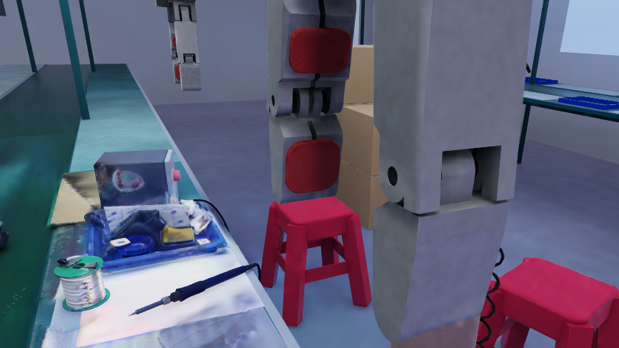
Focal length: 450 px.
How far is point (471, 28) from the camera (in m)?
0.116
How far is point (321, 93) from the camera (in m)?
0.235
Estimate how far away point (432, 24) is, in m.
0.110
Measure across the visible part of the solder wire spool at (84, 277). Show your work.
True size ≈ 8.9 cm
Opposite edges: (82, 256), (89, 310)
Size in the image = √((89 − 82)² + (310 − 256)²) = 54 px
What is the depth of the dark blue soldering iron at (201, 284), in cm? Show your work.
True size ≈ 19.2 cm
Opposite edges: (137, 314), (243, 265)
Size in the image = √((243 − 137)² + (314 − 265)²) = 117 px
Distance = focal length × true size ÷ size in the image = 450 × 19.2 ÷ 117 = 73.8 cm
